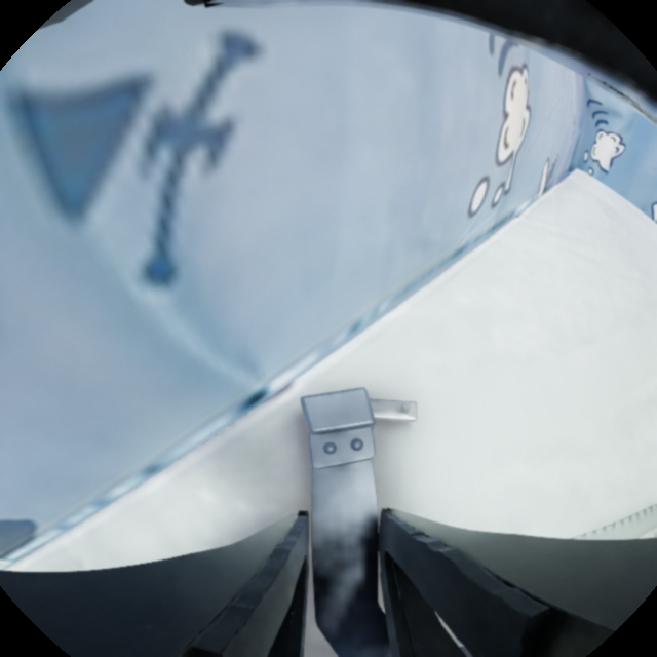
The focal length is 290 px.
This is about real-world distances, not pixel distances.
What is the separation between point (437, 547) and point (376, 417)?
0.057 meters

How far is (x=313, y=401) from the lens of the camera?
0.089m

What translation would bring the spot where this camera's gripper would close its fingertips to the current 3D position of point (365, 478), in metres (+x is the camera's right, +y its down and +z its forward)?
(0.007, -0.013, 0.008)

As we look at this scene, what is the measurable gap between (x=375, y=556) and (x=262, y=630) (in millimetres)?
57

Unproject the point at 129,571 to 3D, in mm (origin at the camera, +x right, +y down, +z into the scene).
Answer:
(-22, 27, 18)

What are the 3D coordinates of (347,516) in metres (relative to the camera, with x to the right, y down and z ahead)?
(0.005, 0.053, 0.069)

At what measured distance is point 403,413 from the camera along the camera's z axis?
0.088 metres

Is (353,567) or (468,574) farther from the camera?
(353,567)

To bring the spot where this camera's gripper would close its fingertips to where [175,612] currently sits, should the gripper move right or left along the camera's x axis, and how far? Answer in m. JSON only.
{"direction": "left", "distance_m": 0.018}

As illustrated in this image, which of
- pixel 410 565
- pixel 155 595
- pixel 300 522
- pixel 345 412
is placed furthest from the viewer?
pixel 345 412

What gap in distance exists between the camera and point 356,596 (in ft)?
0.175

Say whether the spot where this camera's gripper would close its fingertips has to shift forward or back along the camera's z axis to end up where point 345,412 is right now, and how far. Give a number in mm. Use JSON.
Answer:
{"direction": "forward", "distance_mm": 19}

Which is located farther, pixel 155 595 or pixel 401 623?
pixel 401 623

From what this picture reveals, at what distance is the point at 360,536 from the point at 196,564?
55 mm

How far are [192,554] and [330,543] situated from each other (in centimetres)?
4.9

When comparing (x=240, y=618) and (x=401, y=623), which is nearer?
(x=240, y=618)

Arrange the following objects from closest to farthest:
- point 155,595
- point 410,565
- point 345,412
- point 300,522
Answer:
1. point 155,595
2. point 410,565
3. point 300,522
4. point 345,412

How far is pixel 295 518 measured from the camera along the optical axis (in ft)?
0.200

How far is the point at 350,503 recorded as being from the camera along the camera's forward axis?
2.81 inches

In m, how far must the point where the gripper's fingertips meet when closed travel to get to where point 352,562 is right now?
0.010

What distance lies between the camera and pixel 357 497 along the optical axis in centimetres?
7.2

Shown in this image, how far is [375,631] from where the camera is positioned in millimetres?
46

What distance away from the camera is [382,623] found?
47mm

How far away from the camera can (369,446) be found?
8.1 cm

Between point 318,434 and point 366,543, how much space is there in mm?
36

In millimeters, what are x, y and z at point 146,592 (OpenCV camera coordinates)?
(-18, 26, 15)
